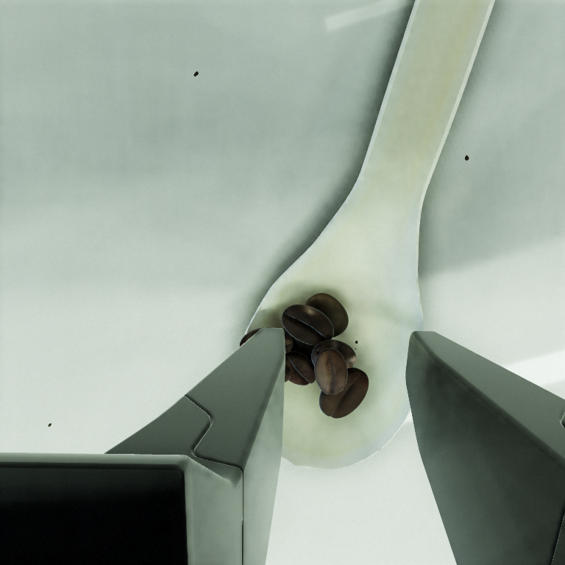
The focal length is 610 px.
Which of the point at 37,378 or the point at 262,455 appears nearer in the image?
the point at 262,455

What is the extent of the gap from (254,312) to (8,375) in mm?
56

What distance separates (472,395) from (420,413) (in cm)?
2.1

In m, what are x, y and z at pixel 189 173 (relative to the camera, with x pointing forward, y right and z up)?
(0.122, -0.019, 0.022)

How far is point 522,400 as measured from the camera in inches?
3.05

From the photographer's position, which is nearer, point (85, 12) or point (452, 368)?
point (452, 368)

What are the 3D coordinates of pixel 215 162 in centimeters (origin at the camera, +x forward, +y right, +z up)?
(12.2, -1.3, 2.4)

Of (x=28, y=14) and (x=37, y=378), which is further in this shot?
(x=37, y=378)

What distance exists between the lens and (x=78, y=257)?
12.7 cm

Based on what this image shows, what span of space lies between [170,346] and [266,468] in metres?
0.058

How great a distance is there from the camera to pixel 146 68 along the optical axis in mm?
117

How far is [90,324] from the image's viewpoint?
131 mm

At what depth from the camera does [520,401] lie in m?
0.077

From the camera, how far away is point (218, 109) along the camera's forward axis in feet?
0.391

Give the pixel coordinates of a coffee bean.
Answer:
(337, 367)

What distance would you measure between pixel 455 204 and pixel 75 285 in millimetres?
80

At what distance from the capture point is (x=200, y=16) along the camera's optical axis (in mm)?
114

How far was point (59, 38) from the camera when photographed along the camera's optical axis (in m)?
0.115
